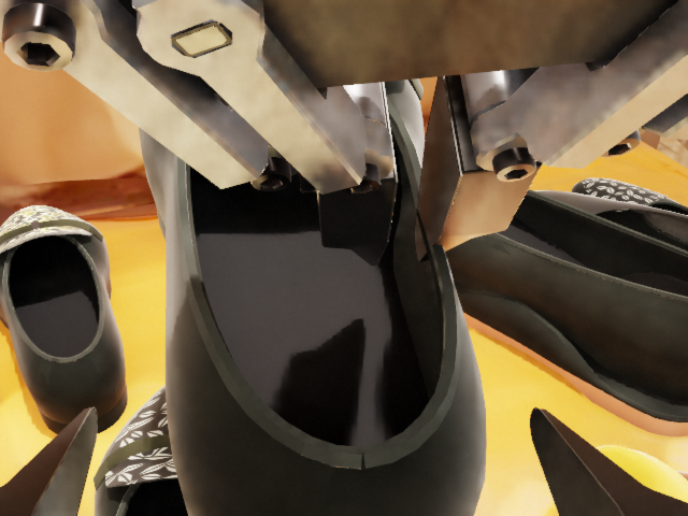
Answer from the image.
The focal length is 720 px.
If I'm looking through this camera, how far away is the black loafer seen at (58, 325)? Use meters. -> 0.482
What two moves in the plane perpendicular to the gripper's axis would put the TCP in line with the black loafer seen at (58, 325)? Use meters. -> left 0.152, then down 0.158
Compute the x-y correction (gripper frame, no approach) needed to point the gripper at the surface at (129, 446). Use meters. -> left 0.069, then down 0.113
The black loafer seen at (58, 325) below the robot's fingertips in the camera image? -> no
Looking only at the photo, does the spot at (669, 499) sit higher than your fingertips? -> no
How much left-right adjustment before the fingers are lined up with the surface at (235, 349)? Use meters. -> left 0.017
